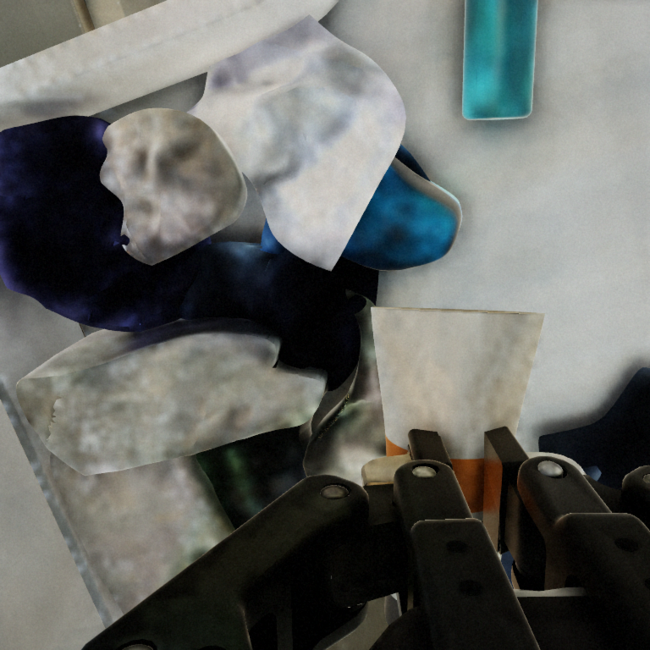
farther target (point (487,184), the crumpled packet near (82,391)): Point (487,184).
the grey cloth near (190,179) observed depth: 22.5 cm.
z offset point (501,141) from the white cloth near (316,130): 4.3 cm.
